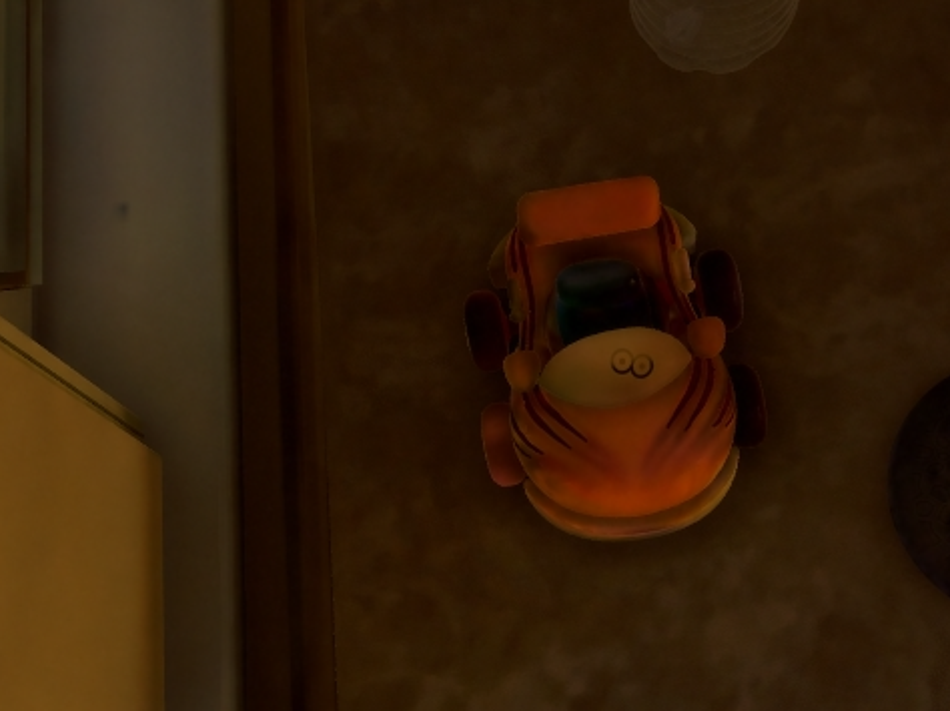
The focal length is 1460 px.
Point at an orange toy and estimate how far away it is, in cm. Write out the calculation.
Location: (584, 403)
Edges: (586, 184), (642, 538)
Span in pixels = √((642 − 586)² + (538 − 184)²) = 358 px
True span ≈ 12.1 cm
Depth = focal length × true span / span in pixels = 1460 × 12.1 / 358 = 49.3 cm
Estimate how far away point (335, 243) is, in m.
0.573
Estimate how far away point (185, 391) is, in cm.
62.1
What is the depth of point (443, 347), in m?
0.555
